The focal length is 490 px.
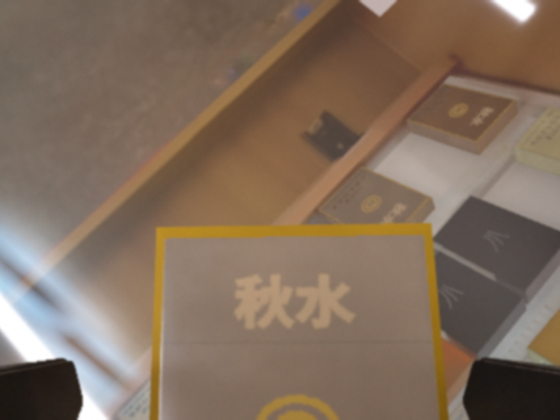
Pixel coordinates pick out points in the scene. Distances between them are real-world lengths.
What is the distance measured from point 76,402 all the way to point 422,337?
7.2 centimetres

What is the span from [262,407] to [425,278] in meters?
0.046

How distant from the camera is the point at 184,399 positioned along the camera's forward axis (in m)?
0.104

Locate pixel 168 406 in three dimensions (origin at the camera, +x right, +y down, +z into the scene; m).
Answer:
(-0.024, 0.042, 0.104)

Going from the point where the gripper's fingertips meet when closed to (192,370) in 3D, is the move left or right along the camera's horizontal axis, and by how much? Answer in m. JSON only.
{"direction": "left", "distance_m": 0.018}

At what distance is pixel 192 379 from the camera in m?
0.105

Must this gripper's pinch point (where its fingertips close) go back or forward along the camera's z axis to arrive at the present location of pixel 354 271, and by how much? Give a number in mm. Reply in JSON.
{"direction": "forward", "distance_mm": 20}

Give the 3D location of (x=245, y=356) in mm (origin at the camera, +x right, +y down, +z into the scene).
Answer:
(-8, 32, 107)

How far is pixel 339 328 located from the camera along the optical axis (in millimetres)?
108

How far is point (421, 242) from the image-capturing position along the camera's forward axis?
0.114 meters

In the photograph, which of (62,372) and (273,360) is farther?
(273,360)

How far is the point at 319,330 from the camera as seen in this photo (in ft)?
0.356

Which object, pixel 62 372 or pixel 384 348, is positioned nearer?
pixel 62 372

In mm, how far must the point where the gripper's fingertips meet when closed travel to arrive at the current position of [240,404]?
17

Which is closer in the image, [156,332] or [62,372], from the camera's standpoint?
[62,372]

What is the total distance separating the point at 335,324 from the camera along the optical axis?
0.357ft

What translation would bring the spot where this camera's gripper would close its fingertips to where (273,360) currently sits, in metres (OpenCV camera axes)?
(0.000, 0.001, 0.014)

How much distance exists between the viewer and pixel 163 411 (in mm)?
104

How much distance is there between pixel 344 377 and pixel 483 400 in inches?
1.13

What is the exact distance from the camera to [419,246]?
114 millimetres

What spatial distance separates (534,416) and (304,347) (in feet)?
0.156

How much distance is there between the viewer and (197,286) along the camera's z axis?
0.364 feet

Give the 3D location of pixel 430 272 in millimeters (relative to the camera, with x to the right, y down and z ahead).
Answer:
(34, 14, 112)
